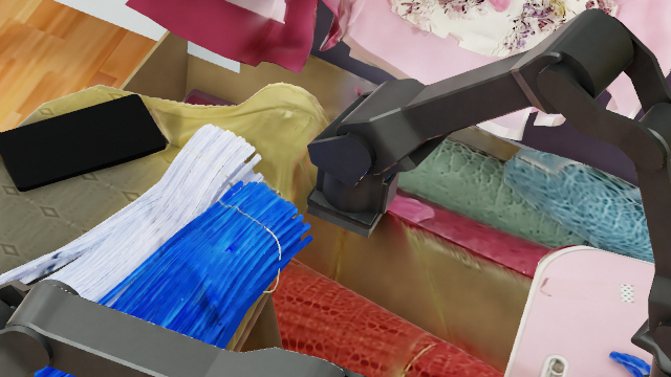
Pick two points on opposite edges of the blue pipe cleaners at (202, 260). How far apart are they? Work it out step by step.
Physical span ~ 9.4 cm
Edge pixels: (177, 231), (247, 310)
Span in pixels = sqrt((247 - 177)**2 + (310 - 231)**2) = 106 px
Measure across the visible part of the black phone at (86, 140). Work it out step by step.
Physical span ~ 15.1 cm
Edge pixels: (3, 164), (153, 121)
Span in pixels = sqrt((153 - 3)**2 + (164 - 121)**2) = 156 px
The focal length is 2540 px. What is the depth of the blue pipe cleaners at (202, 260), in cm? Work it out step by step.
Depth = focal length * physical span / span in pixels = 2540 * 9.4 / 106 = 225.2 cm
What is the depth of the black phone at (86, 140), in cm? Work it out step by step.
Depth = focal length * physical span / span in pixels = 2540 * 15.1 / 156 = 245.9 cm
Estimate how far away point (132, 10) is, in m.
2.840
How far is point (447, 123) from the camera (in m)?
2.130
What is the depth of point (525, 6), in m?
2.522
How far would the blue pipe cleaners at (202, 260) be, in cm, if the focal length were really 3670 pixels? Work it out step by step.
Depth = focal length * physical span / span in pixels = 3670 * 9.4 / 106 = 325.5 cm
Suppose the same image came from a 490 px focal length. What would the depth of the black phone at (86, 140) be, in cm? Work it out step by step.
Depth = focal length * physical span / span in pixels = 490 * 15.1 / 156 = 47.4 cm
